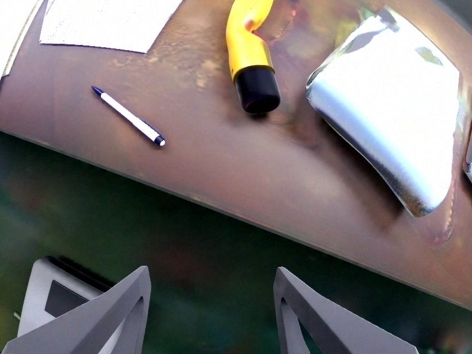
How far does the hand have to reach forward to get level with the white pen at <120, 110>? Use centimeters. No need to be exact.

Still 20 centimeters.

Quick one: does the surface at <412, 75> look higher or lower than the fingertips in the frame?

The surface at <412, 75> is higher in the frame.

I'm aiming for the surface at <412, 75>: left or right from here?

The answer is right.

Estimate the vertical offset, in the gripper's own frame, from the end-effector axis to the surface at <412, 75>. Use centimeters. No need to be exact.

The gripper should go 13 centimeters up.

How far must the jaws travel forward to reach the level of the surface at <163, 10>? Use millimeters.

305 millimeters more.

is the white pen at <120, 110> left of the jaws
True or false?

True

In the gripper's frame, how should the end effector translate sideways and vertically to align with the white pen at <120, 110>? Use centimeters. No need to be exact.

It's 11 centimeters left and 6 centimeters up.

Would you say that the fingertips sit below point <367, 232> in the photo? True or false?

True.

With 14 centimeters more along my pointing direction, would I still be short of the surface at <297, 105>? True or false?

True

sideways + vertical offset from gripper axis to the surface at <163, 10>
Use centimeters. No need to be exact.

Move the gripper 7 centimeters left and 21 centimeters up.

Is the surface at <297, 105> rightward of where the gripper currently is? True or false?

True

